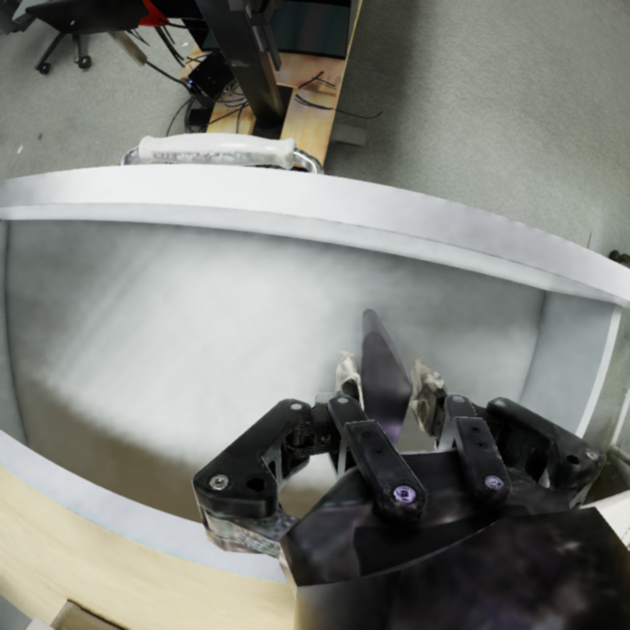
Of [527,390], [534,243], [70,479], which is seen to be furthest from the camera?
[527,390]

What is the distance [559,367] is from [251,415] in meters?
0.248

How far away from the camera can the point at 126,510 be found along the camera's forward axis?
127 mm

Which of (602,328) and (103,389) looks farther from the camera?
(103,389)

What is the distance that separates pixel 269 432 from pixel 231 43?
667mm

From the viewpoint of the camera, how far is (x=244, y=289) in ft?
0.727

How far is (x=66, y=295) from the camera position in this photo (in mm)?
227

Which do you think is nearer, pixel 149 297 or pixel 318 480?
pixel 149 297

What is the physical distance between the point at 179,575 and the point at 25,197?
223 mm

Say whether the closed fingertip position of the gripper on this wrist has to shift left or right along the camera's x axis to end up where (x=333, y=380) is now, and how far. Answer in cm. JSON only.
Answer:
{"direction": "left", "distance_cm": 2.3}

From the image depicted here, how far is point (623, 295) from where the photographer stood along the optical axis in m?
0.110

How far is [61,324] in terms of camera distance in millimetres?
232

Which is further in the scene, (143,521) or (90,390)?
(90,390)

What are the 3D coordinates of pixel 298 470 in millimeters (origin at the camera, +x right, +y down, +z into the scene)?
(-7, 61, 112)

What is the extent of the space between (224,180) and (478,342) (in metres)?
0.213

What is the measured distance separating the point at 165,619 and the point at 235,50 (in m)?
0.814

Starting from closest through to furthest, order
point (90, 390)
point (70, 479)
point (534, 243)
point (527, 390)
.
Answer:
point (534, 243) → point (70, 479) → point (527, 390) → point (90, 390)

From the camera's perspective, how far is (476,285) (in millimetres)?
216

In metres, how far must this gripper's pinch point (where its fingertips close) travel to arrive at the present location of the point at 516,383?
0.153

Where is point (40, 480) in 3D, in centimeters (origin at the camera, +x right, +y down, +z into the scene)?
(-16.7, 10.1, 11.8)

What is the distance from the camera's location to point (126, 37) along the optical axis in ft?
0.957

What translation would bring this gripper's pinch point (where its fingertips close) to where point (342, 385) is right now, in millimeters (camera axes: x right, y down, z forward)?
(-24, -2, -32)

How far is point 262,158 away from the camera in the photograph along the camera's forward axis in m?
0.156

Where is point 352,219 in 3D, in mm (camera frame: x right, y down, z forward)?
(14, -35, 111)

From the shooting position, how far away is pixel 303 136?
794mm

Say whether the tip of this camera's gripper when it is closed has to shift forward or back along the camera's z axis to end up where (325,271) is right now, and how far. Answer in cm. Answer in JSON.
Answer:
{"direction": "forward", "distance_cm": 4.7}

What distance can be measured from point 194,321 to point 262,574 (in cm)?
17.9
